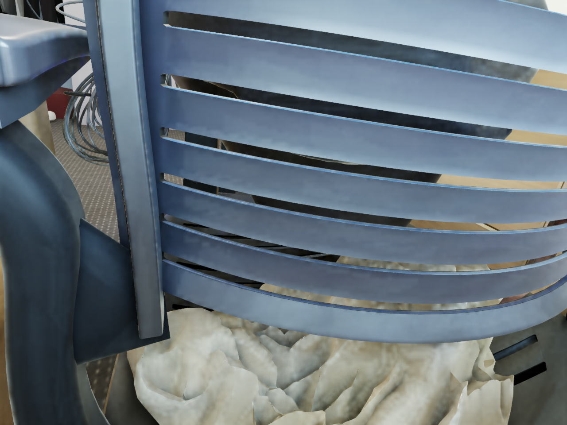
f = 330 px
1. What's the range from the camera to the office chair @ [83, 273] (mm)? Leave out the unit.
165
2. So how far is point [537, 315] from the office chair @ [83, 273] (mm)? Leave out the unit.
277
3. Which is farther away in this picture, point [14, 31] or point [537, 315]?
point [537, 315]
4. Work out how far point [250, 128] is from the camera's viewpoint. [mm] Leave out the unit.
156
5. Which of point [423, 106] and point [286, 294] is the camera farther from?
point [286, 294]
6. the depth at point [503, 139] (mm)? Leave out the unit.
258
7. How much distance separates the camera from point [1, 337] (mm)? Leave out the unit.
415
